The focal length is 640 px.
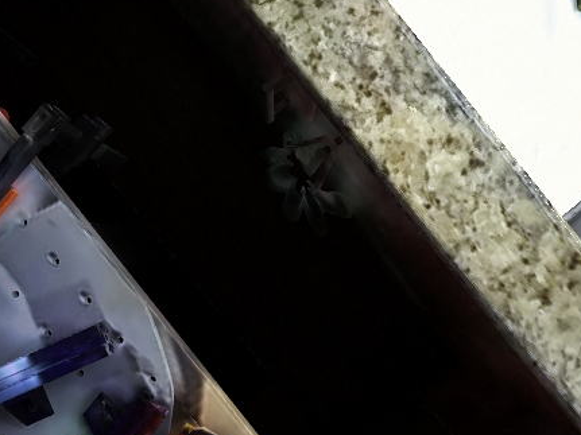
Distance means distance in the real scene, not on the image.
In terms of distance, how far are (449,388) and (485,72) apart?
2.175ft

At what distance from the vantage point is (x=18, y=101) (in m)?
1.349

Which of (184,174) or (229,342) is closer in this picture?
(229,342)

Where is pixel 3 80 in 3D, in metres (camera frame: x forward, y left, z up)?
(1.349, 0.615, 0.295)

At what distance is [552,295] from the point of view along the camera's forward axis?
49.7 cm

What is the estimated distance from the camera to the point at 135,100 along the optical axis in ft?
4.447

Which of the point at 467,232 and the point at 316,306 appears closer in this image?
the point at 467,232

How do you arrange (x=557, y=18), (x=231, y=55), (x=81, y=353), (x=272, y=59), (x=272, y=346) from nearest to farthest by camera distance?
(x=81, y=353) < (x=557, y=18) < (x=272, y=59) < (x=231, y=55) < (x=272, y=346)

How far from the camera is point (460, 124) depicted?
0.499 metres

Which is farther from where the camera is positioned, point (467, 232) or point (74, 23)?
point (74, 23)

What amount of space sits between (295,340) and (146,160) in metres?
0.498

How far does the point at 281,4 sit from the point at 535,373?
35.7 cm

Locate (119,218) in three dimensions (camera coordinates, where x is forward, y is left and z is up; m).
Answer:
(1.161, 0.314, -0.002)

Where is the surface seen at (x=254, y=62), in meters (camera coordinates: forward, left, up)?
(0.863, 0.050, 0.211)

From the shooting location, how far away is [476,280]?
49.7 centimetres

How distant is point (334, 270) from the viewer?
135.8cm

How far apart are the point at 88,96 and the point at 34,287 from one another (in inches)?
37.07

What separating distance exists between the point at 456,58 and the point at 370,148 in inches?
8.87

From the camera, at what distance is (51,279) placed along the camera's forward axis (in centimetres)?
49.7

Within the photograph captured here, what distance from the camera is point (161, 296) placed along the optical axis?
3.797 feet

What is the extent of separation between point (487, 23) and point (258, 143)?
74.9 cm

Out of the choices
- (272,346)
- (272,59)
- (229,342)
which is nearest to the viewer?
(272,59)

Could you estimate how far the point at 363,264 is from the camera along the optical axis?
4.461 ft
